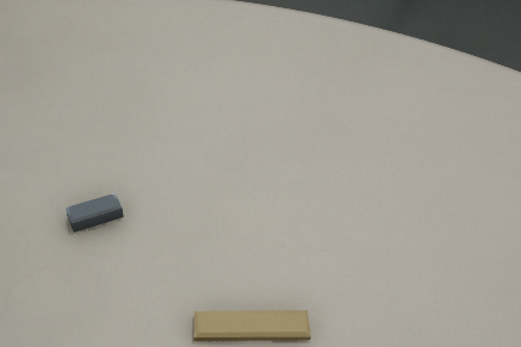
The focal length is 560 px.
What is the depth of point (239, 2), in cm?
34.1
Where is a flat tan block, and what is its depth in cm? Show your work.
Pixel: (280, 330)
Opposite edges: (194, 325), (309, 325)
Apparent size = 309 − 194 = 115 px
Actual size ≈ 4.0 cm
Distance = focal length × actual size ÷ apparent size = 560 × 4.0 ÷ 115 = 19.5 cm
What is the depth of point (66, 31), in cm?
31.2
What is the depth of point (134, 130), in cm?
26.3
